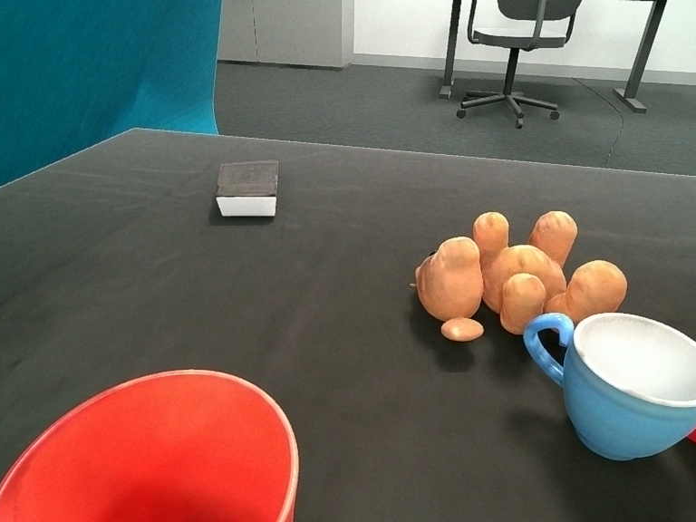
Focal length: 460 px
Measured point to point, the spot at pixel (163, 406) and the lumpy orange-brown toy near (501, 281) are 21.3 cm apart.
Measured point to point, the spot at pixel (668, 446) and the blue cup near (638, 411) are 3.1 cm apart.
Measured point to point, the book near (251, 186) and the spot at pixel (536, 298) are 28.1 cm apart.
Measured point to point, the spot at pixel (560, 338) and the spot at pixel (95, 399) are 20.1 cm apart.
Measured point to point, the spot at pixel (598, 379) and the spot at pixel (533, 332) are 4.3 cm apart.
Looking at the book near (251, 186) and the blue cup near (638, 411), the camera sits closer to the blue cup.
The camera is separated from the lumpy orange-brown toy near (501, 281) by 29.2 cm.
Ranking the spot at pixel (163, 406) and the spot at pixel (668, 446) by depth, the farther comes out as the spot at pixel (668, 446).
